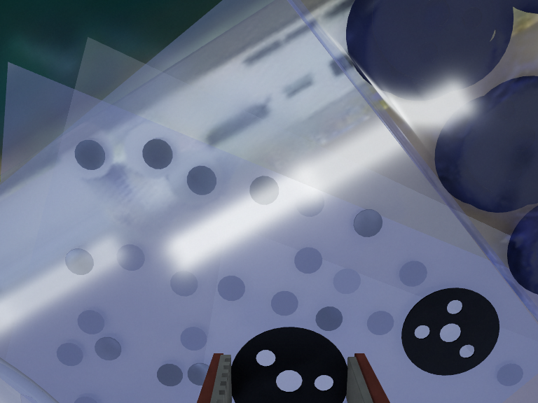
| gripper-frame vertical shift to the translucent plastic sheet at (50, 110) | up: 4 in |
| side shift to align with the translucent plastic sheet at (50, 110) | left: 4 in |
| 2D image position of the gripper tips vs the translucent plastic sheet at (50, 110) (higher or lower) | lower |
